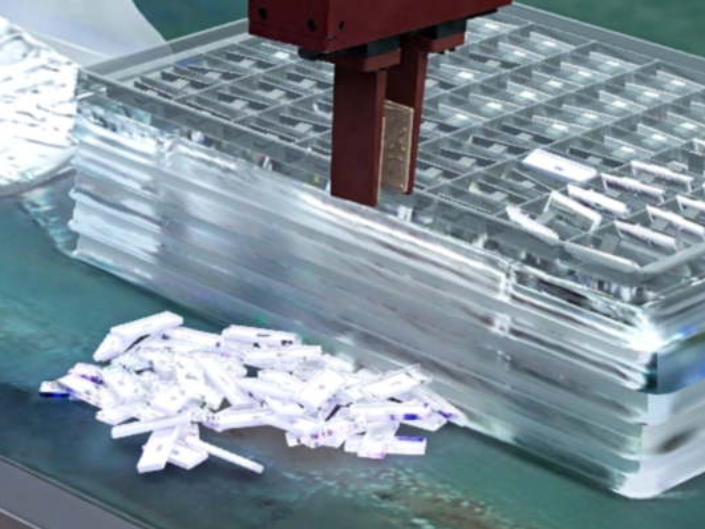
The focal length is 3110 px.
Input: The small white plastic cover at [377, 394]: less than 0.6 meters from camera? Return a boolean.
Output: false
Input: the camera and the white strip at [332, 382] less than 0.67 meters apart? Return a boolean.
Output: false
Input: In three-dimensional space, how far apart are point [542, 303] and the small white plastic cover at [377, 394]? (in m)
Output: about 0.09 meters
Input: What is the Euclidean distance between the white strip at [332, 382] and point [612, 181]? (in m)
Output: about 0.16 meters
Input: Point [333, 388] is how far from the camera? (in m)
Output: about 1.42 meters
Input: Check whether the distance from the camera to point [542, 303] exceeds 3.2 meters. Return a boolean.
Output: false
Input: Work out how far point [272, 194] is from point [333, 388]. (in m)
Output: about 0.12 meters
